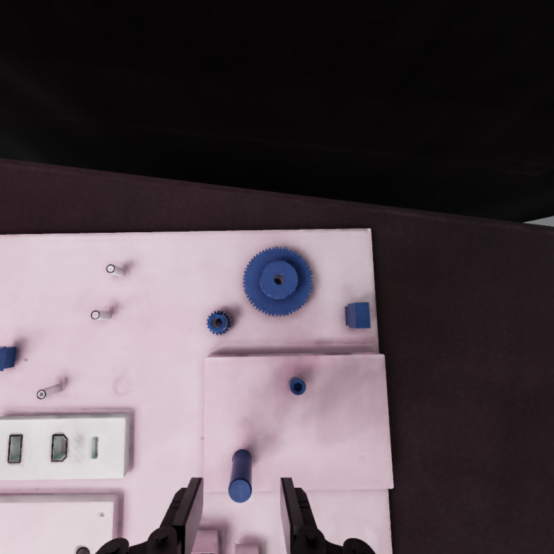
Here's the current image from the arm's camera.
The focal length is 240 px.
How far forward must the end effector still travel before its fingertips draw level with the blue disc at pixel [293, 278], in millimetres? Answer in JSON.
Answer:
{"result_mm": 41}
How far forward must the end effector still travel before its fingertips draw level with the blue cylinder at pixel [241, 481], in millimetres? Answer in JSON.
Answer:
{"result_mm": 13}
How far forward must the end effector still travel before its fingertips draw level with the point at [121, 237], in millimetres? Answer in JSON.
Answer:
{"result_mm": 62}
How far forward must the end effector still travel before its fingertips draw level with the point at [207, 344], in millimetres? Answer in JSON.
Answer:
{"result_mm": 62}
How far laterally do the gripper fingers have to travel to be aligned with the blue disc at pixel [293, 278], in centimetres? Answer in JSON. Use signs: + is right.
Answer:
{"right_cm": 4.0}
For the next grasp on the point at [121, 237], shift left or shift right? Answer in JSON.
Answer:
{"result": "left"}
